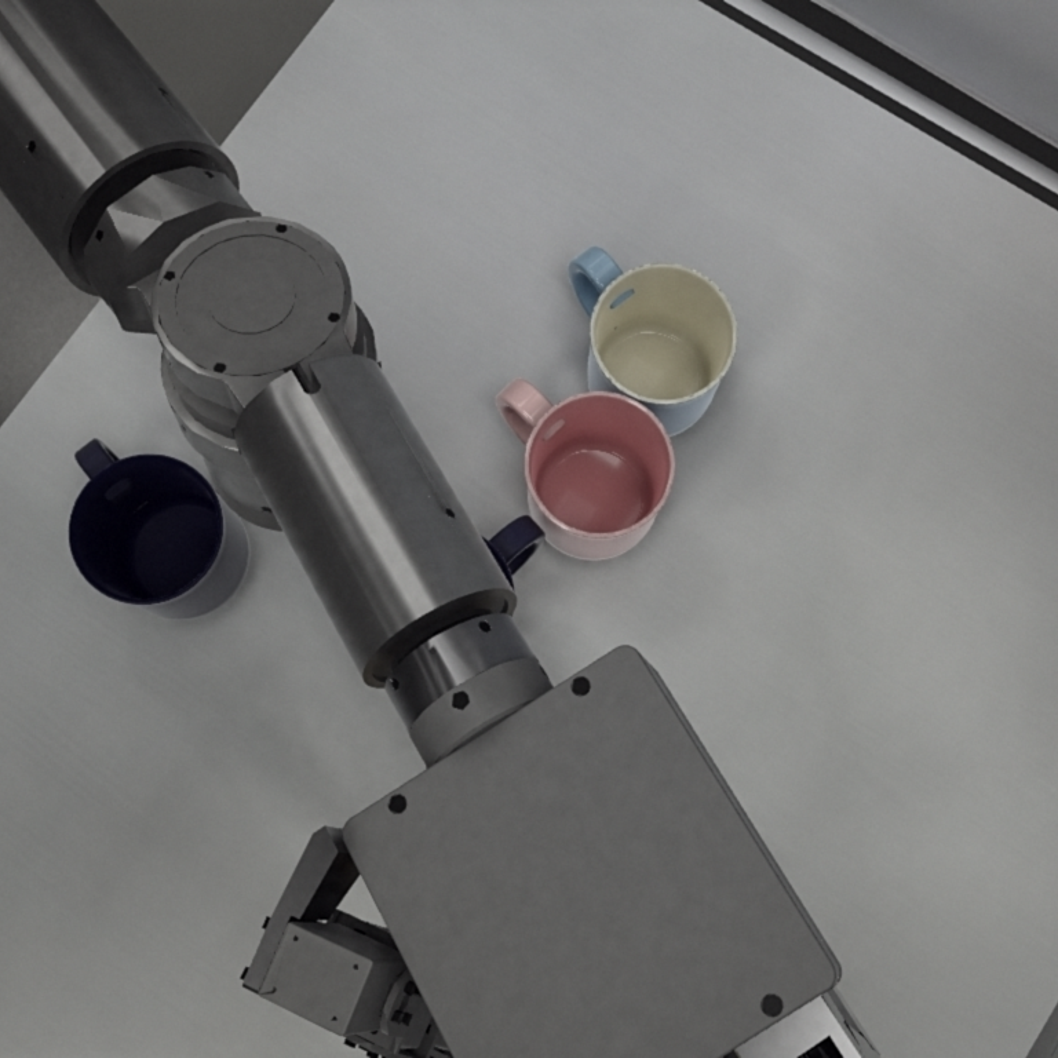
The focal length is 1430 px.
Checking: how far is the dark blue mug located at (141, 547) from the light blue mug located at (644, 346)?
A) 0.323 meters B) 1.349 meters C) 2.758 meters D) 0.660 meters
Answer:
A) 0.323 meters
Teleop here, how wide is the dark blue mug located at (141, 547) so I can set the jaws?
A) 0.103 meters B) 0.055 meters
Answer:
A) 0.103 meters
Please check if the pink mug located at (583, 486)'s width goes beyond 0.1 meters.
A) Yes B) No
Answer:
B) No
